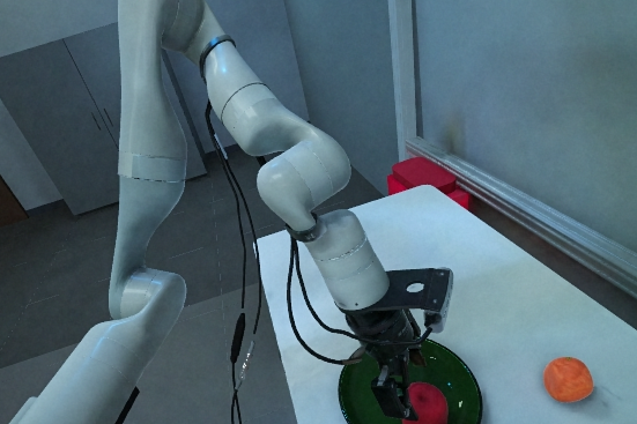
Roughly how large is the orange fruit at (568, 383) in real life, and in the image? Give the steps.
True size ≈ 6.4 cm
Edges: (568, 357), (568, 401)
Size in pixels = 401 − 357 = 44 px
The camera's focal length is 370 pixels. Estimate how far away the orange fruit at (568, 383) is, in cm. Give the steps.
Distance from the camera = focal length × true size / size in pixels = 370 × 6.4 / 44 = 53.8 cm
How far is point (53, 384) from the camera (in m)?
0.43
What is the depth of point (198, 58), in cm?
51.9
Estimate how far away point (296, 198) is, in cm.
38.7
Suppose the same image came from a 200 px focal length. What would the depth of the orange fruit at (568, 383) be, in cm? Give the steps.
Distance from the camera = focal length × true size / size in pixels = 200 × 6.4 / 44 = 29.1 cm
